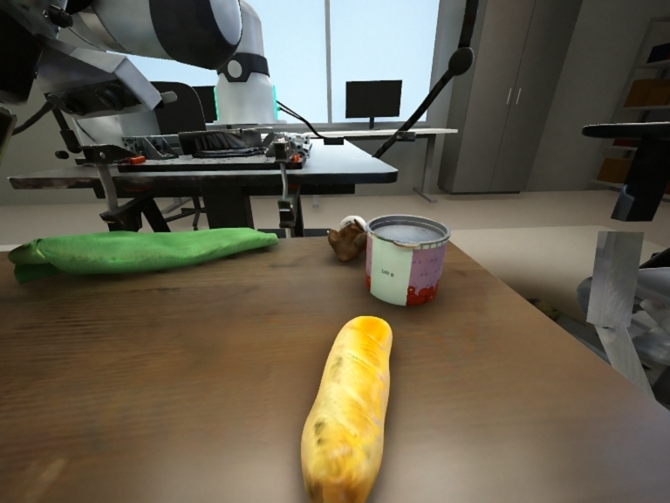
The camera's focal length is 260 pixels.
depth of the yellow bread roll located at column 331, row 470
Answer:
Looking through the camera, the yellow bread roll located at column 331, row 470 is about 90 mm away.
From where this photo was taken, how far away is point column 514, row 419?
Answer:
Point column 514, row 419 is at a depth of 128 mm.
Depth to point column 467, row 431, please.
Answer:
The scene depth at point column 467, row 431 is 123 mm.
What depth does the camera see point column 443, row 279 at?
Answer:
Point column 443, row 279 has a depth from the camera of 245 mm.
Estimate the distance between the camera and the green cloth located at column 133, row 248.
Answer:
The distance between the lens and the green cloth located at column 133, row 248 is 253 mm.
